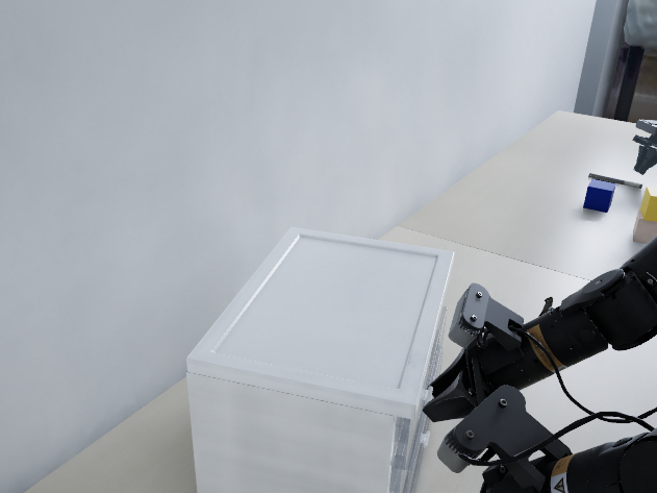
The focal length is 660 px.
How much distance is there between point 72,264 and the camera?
0.79 m

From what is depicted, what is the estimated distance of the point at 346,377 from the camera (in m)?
0.68

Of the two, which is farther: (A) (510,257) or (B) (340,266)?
(A) (510,257)

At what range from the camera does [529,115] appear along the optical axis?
2238 millimetres

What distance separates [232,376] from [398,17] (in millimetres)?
878

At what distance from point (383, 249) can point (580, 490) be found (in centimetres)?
55.5

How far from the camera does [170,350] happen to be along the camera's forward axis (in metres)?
0.99

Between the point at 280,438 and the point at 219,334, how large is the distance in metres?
0.13

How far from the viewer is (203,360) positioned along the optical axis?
69.6 centimetres

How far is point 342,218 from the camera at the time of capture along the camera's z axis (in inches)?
52.40

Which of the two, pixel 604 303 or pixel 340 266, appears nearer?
pixel 604 303

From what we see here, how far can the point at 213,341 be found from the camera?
727 millimetres

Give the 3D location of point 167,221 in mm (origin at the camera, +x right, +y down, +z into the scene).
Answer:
(-224, -35, 911)

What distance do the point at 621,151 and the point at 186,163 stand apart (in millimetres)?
1664

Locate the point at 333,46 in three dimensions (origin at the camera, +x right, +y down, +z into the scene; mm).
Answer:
(9, -345, 1136)

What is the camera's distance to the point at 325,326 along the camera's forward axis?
2.509 ft

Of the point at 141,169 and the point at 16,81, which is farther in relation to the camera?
the point at 141,169
